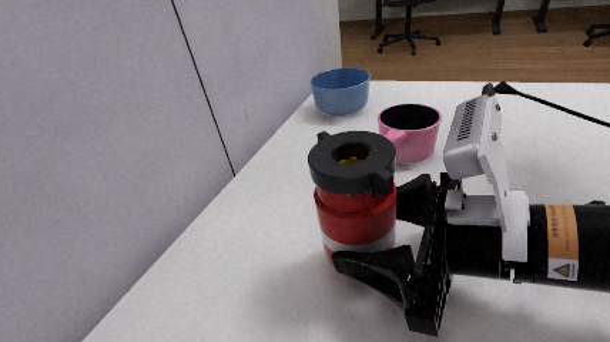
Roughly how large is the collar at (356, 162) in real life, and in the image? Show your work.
Real span ≈ 6.6 cm
Edge pixels: (307, 161), (395, 164)
Span in pixels = √((395 - 307)² + (164 - 161)²) = 88 px
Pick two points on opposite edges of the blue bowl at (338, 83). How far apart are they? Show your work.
Real span ≈ 10.3 cm
Edge pixels: (312, 92), (369, 92)
Span in pixels = 369 - 312 = 57 px
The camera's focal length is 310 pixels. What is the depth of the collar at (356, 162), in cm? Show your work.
Distance = focal length × real span / span in pixels = 310 × 6.6 / 88 = 23.2 cm
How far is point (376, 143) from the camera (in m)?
0.246
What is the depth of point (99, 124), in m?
0.292
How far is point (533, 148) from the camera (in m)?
0.435
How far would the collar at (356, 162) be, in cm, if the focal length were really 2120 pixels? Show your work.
Distance = focal length × real span / span in pixels = 2120 × 6.6 / 88 = 159.0 cm
